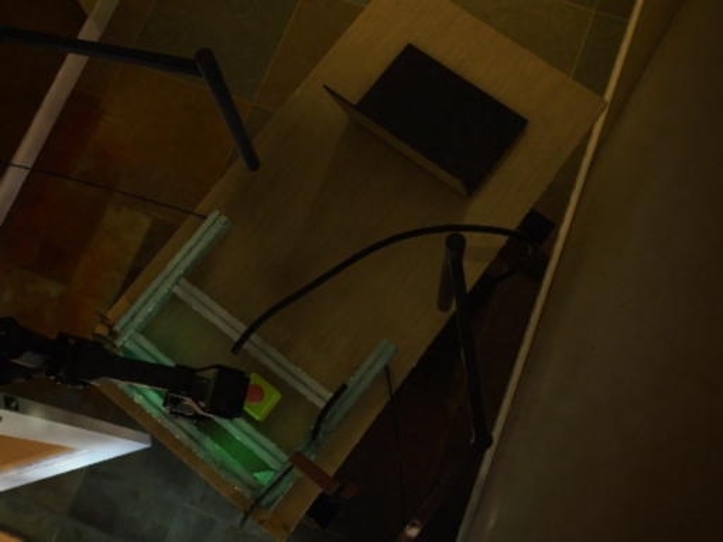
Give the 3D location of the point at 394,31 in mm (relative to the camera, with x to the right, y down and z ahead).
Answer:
(79, -569, 1926)

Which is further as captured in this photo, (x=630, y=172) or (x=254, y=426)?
(x=254, y=426)

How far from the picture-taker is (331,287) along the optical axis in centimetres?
176.1

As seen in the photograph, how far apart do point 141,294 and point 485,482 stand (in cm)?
108.6

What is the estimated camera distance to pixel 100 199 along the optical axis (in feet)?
8.71

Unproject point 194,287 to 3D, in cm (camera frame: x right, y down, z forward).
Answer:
(-35.9, 3.5, 173.8)

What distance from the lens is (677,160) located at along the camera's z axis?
1100mm

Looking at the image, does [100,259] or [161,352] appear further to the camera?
[100,259]

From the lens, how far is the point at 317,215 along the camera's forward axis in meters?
1.81

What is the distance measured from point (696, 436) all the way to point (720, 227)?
233 mm

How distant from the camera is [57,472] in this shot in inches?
91.58

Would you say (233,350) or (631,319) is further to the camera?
(233,350)

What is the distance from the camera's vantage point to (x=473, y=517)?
2.21 m

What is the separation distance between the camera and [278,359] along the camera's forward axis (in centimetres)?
168.5

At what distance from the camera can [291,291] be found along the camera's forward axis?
1764 millimetres

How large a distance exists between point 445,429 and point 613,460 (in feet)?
5.12

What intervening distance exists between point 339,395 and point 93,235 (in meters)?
1.33
